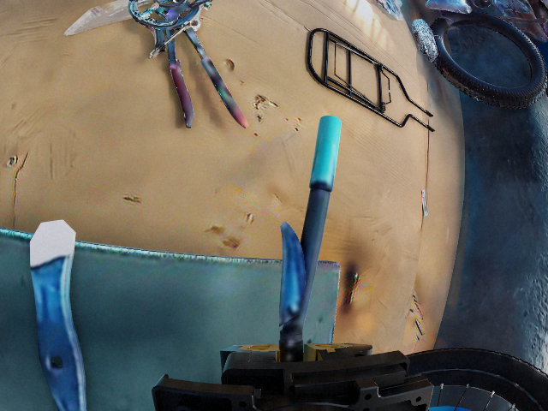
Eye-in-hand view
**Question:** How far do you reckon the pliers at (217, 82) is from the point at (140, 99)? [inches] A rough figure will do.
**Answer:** Just about 4 in.

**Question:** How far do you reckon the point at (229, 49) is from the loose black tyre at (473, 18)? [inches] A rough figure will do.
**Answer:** Just about 34 in.

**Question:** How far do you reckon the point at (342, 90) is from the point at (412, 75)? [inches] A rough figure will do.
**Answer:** Just about 11 in.

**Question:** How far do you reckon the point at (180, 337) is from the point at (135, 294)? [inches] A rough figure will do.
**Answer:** Just about 2 in.

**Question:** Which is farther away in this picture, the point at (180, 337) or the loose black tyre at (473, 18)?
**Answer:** I'd go with the loose black tyre at (473, 18).

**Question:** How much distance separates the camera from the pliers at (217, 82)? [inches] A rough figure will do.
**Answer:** About 12 in from the camera.

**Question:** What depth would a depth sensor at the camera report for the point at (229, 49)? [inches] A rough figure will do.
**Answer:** Close to 13 in.

